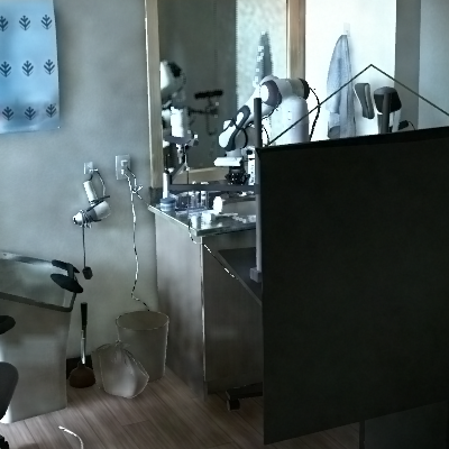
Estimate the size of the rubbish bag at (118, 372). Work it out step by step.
Actual span ~ 27.4 cm
Edge pixels: (101, 345), (133, 397)
Apparent span = sqrt((133 - 101)**2 + (397 - 345)**2) = 61 px
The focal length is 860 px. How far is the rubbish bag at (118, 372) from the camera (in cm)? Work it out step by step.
Distance = focal length * actual span / apparent span = 860 * 27.4 / 61 = 386.3 cm
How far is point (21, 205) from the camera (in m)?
3.972
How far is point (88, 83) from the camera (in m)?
3.996
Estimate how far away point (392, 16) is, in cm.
372.0
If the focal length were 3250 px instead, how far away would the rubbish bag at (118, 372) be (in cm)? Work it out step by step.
Distance = focal length * actual span / apparent span = 3250 * 27.4 / 61 = 1459.8 cm
